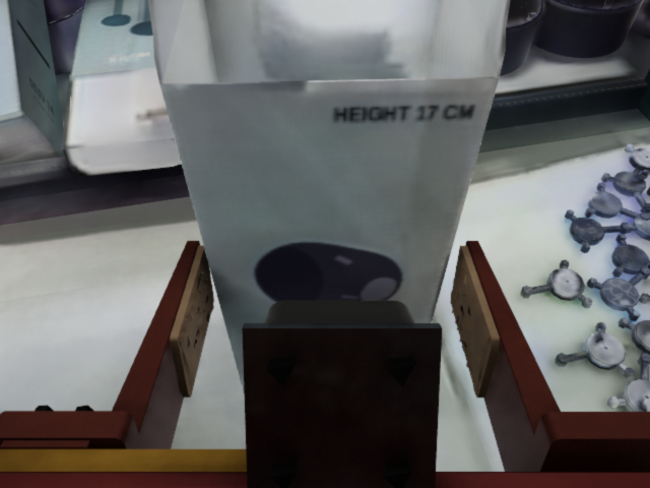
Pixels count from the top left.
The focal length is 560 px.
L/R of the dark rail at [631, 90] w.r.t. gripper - Right.
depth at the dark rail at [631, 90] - 0.381 m.
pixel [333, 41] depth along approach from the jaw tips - 0.041 m.
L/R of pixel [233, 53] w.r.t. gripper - Left.
